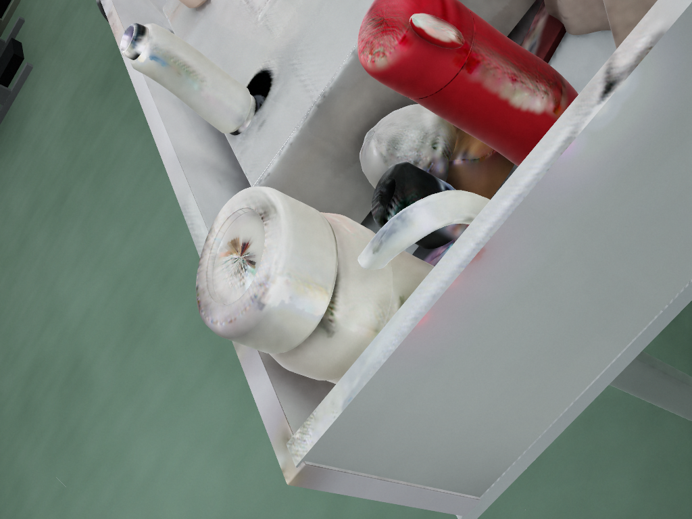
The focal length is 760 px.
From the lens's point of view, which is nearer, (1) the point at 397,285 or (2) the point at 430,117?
(1) the point at 397,285

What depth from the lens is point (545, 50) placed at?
1.861ft

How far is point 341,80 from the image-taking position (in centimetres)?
55.7

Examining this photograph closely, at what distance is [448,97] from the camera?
0.437 meters

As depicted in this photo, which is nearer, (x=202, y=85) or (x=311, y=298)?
(x=311, y=298)

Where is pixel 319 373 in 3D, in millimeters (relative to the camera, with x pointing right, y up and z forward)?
(-15, -63, 421)

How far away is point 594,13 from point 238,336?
34.5 centimetres

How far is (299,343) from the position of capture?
401 millimetres

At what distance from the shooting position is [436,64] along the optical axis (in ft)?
1.369

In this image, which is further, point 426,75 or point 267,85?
point 267,85

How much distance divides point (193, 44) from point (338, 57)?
0.868ft

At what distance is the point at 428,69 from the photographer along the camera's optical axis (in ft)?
1.371

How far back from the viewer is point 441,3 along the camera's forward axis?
16.43 inches

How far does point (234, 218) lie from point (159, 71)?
0.209 meters

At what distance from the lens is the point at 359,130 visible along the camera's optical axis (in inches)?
23.25

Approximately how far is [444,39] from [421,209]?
10.3 cm

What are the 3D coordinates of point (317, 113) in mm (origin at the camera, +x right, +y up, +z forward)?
(-21, 109, 566)
